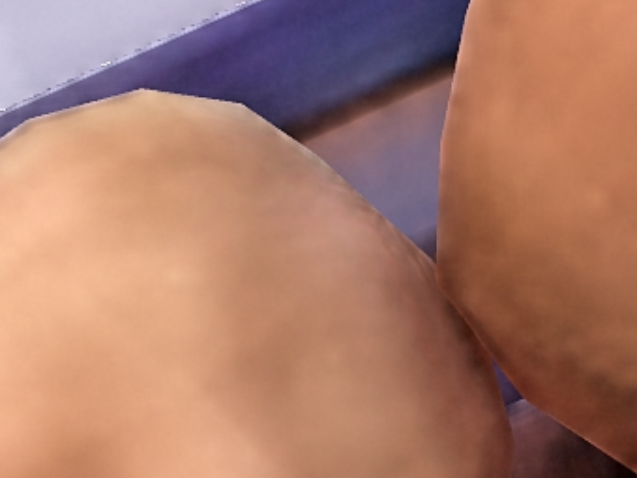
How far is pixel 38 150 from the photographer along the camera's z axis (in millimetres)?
84

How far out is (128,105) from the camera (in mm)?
86

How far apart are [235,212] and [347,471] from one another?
1.3 cm

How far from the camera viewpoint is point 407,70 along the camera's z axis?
9.8 centimetres

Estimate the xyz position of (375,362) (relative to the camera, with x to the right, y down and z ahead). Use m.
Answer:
(0.003, 0.006, 0.080)

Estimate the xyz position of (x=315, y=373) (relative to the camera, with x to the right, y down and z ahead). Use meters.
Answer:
(0.000, 0.006, 0.078)

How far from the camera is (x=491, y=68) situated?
8.0cm

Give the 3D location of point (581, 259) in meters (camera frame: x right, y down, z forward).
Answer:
(0.012, 0.001, 0.077)

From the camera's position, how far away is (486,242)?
80mm

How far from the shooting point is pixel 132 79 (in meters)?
0.097

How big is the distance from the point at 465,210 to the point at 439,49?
0.019 m

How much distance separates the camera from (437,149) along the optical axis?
4.32 inches

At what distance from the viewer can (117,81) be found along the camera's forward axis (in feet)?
0.317

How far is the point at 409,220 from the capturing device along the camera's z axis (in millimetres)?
121
